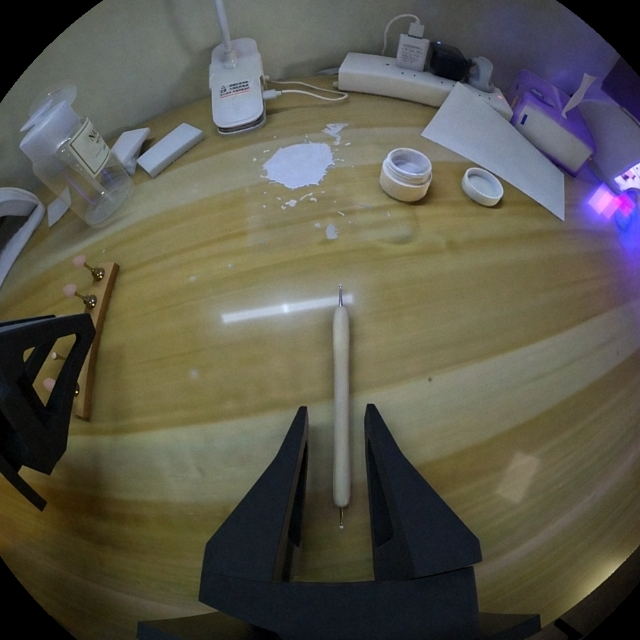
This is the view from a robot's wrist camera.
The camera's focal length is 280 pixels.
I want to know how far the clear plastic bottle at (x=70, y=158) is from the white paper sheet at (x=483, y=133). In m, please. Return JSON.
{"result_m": 0.347}
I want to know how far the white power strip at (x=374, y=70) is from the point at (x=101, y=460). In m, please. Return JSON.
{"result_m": 0.406}
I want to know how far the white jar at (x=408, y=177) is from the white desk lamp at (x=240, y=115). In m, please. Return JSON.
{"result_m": 0.159}
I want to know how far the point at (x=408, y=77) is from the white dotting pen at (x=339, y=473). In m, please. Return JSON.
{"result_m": 0.336}
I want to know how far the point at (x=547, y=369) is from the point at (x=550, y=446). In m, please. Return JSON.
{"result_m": 0.052}
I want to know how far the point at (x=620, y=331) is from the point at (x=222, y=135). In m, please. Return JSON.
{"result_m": 0.400}
